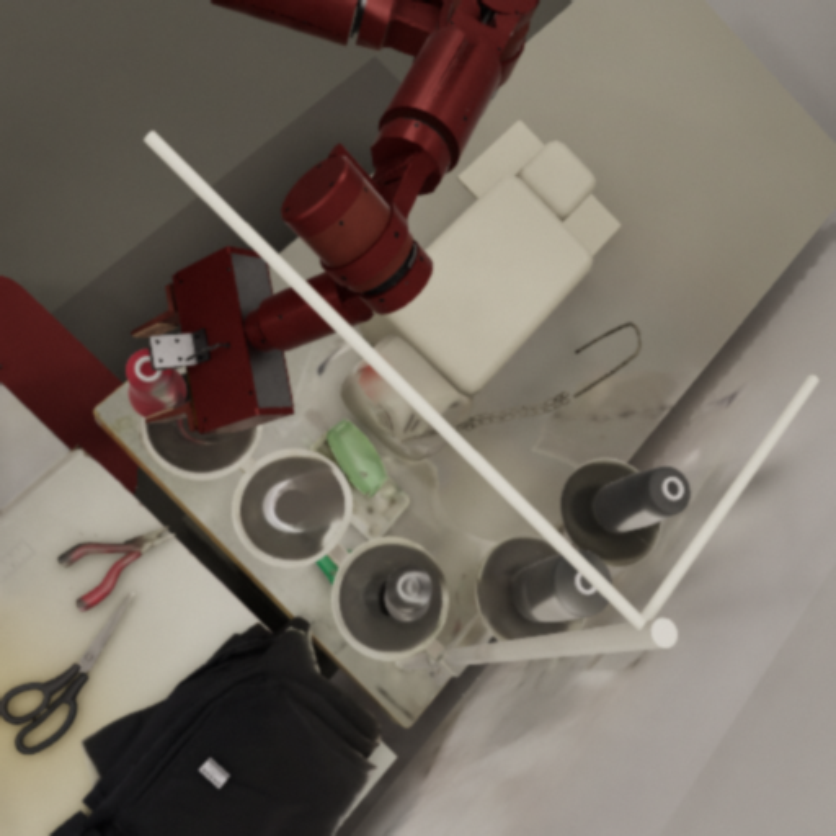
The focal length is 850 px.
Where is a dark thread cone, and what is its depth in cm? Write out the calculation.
Position in the image: (624, 506)
Edges: (634, 473), (651, 525)
Size in pixels = sqrt((651 - 634)**2 + (525 - 473)**2) = 55 px
Physical size ~ 5.6 cm
Distance = focal length * physical size / size in pixels = 850 * 5.6 / 55 = 86.5 cm
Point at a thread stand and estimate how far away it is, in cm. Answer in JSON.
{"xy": [284, 487], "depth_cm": 88.2}
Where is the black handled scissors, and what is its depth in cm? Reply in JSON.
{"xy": [82, 668], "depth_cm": 91.4}
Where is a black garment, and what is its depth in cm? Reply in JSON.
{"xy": [260, 720], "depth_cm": 91.4}
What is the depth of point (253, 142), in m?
1.98
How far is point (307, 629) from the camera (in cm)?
99.0
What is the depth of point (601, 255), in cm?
126.2
